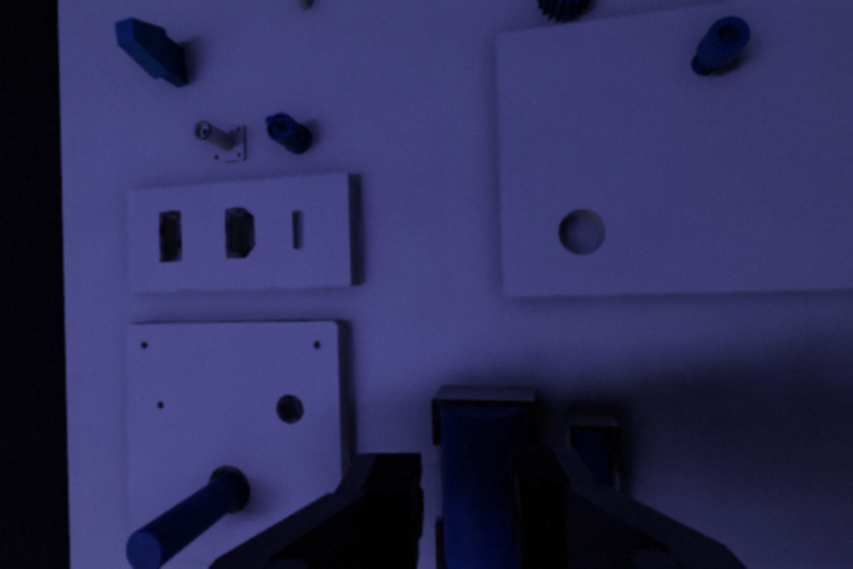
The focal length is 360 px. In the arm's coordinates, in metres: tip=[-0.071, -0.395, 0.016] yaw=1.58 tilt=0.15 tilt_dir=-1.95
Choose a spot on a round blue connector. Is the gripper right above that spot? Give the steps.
Round blue connector: pixel (299, 137)
Going straight down, the gripper lands at: (482, 405)
Offset right in the image ≈ -0.079 m
Offset up in the image ≈ 0.116 m
Image right, in the arm's axes = (cos(yaw), sin(yaw)) = (cos(1.58), sin(1.58)) = (-0.009, 1.000)
Image up, in the arm's axes = (-sin(yaw), cos(yaw)) = (-1.000, -0.009)
Move = offset right · image right + offset up · image up = -0.079 · (-0.009, 1.000) + 0.116 · (-1.000, -0.009) = (-0.115, -0.080) m
Goal = tip + move = (-0.071, -0.395) + (-0.115, -0.080) = (-0.186, -0.475) m
Length of the move = √((-0.115)² + (-0.080)²) = 0.140 m
Lined up (within 0.02 m)? 0.140 ≥ 0.02, so no
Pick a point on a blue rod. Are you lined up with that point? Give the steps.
Blue rod: pixel (158, 538)
Going straight down, the gripper lands at: (482, 405)
Offset right in the image ≈ -0.114 m
Offset up in the image ≈ -0.039 m
Image right, in the arm's axes = (cos(yaw), sin(yaw)) = (cos(1.58), sin(1.58)) = (-0.009, 1.000)
Image up, in the arm's axes = (-sin(yaw), cos(yaw)) = (-1.000, -0.009)
Move = offset right · image right + offset up · image up = -0.114 · (-0.009, 1.000) + (-0.039) · (-1.000, -0.009) = (0.040, -0.114) m
Goal = tip + move = (-0.071, -0.395) + (0.040, -0.114) = (-0.031, -0.509) m
Length of the move = √(0.040² + (-0.114)²) = 0.121 m
Lined up (within 0.02 m)? 0.121 ≥ 0.02, so no
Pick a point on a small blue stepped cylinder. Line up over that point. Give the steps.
Small blue stepped cylinder: pixel (714, 49)
Going straight down, the gripper lands at: (482, 405)
Offset right in the image ≈ 0.081 m
Offset up in the image ≈ 0.118 m
Image right, in the arm's axes = (cos(yaw), sin(yaw)) = (cos(1.58), sin(1.58)) = (-0.009, 1.000)
Image up, in the arm's axes = (-sin(yaw), cos(yaw)) = (-1.000, -0.009)
Move = offset right · image right + offset up · image up = 0.081 · (-0.009, 1.000) + 0.118 · (-1.000, -0.009) = (-0.119, 0.080) m
Goal = tip + move = (-0.071, -0.395) + (-0.119, 0.080) = (-0.190, -0.315) m
Length of the move = √((-0.119)² + 0.080²) = 0.143 m
Lined up to begin with (within 0.02 m)? 0.143 ≥ 0.02, so no
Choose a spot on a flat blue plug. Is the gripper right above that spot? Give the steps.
Flat blue plug: pixel (144, 34)
Going straight down, the gripper lands at: (482, 405)
Offset right in the image ≈ -0.142 m
Offset up in the image ≈ 0.162 m
Image right, in the arm's axes = (cos(yaw), sin(yaw)) = (cos(1.58), sin(1.58)) = (-0.009, 1.000)
Image up, in the arm's axes = (-sin(yaw), cos(yaw)) = (-1.000, -0.009)
Move = offset right · image right + offset up · image up = -0.142 · (-0.009, 1.000) + 0.162 · (-1.000, -0.009) = (-0.161, -0.143) m
Goal = tip + move = (-0.071, -0.395) + (-0.161, -0.143) = (-0.232, -0.538) m
Length of the move = √((-0.161)² + (-0.143)²) = 0.215 m
Lined up (within 0.02 m)? 0.215 ≥ 0.02, so no
